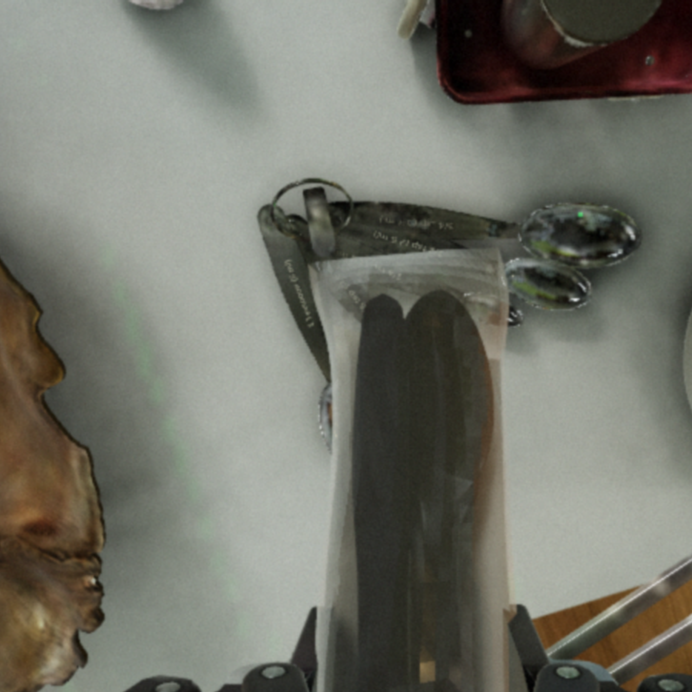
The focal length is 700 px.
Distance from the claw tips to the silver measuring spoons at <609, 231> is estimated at 18.7 centimetres.
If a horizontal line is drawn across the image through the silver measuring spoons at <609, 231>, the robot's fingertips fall below it.
